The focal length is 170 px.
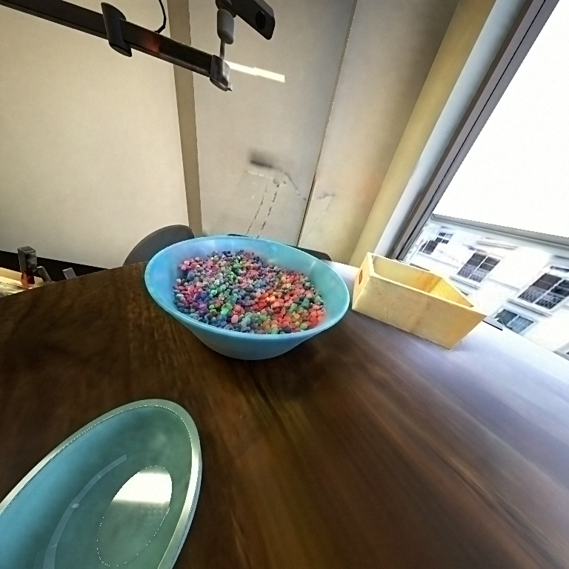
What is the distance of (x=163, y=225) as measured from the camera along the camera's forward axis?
5.362ft

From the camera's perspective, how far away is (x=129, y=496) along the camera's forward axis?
0.076 metres

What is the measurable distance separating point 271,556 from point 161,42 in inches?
26.87

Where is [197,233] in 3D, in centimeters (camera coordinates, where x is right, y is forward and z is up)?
(-86.5, 164.8, 51.2)

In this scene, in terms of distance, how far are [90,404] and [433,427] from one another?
0.246 metres

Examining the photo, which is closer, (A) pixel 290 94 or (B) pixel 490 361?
(B) pixel 490 361

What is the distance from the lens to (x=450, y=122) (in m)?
0.960

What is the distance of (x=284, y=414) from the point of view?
0.120 meters

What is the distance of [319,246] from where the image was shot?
1.702m

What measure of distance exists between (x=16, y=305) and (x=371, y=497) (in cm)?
30.8

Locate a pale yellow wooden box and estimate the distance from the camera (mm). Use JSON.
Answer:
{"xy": [423, 305], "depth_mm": 211}

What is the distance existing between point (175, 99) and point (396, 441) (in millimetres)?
1988

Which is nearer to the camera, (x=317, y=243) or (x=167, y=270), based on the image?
(x=167, y=270)

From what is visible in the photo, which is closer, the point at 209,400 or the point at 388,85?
the point at 209,400

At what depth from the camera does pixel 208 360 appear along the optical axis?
141mm

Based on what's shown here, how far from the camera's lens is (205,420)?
0.108 metres

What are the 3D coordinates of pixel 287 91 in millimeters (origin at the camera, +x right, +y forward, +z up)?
(18, 1147, 1335)

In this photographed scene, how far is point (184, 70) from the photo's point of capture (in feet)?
3.627
